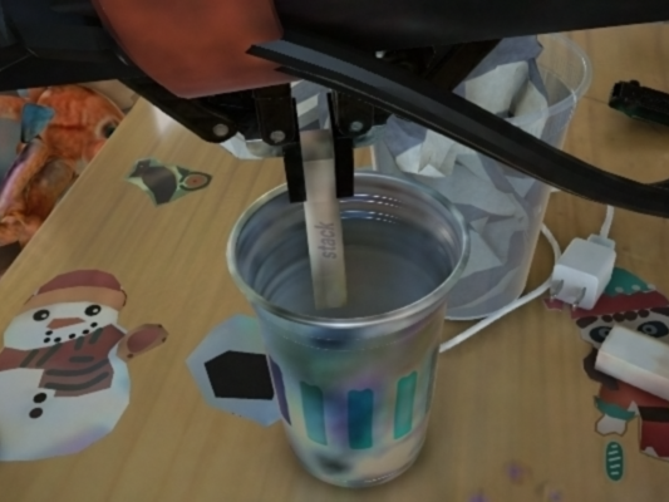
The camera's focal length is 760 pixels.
What is the depth value of the rectangular wooden block at pixel x=650, y=368? In meters, please.
About 0.379 m.
What's the range from the camera to the white cable at pixel x=527, y=299? In meters, please.
About 0.423 m.
distance the rectangular wooden block at pixel x=650, y=368 and the white charger at pixel x=580, y=275
In meters, please.
About 0.064 m.
Estimate, in the real 3D scene, the distance from pixel x=252, y=21 to pixel x=496, y=459. In meters, please.
About 0.308 m.
